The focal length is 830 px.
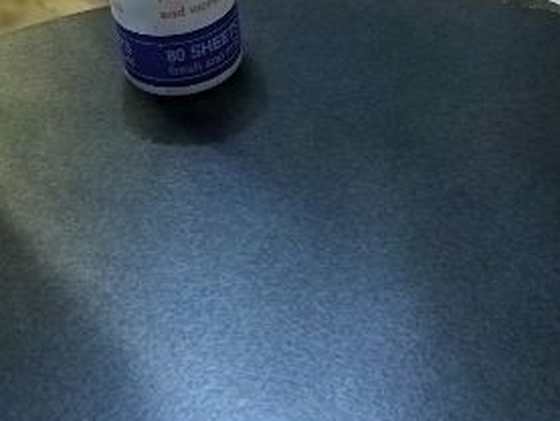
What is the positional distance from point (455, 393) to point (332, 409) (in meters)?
0.070

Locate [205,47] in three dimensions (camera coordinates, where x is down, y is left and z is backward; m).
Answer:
(-0.134, 0.062, -0.668)

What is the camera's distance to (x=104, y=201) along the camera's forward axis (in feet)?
2.027

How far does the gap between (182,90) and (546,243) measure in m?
0.311

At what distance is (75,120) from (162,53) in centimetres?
9.5

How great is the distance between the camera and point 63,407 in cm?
50.2

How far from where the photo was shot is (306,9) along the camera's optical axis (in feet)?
2.552

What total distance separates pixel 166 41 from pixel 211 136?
8.5cm

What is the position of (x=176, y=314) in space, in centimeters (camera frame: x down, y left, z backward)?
(6.6, 6.7, -54.3)

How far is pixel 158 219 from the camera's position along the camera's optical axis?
60.1cm

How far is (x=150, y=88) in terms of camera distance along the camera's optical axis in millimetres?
696

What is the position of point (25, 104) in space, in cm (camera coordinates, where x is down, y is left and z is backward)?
(-9.2, 22.3, -70.6)

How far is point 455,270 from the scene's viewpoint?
554mm

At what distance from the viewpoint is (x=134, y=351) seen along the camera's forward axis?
52.6 centimetres

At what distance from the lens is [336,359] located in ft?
1.686

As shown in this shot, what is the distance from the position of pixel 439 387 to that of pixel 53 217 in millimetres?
297

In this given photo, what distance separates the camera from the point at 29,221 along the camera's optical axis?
608 mm
